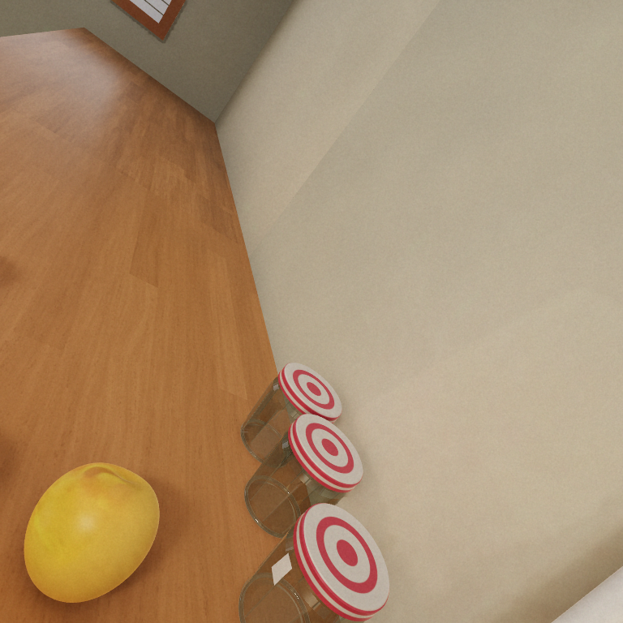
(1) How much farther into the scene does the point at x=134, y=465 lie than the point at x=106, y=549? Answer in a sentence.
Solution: Depth difference is 15.1 centimetres.
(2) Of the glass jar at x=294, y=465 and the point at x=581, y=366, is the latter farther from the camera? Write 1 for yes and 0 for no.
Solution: 0
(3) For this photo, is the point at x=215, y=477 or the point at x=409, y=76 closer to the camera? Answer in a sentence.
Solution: The point at x=215, y=477 sits closer.
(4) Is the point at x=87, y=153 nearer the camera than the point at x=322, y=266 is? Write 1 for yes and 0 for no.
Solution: 0
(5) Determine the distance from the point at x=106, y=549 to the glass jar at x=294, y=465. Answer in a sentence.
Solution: My estimate is 19.8 centimetres.
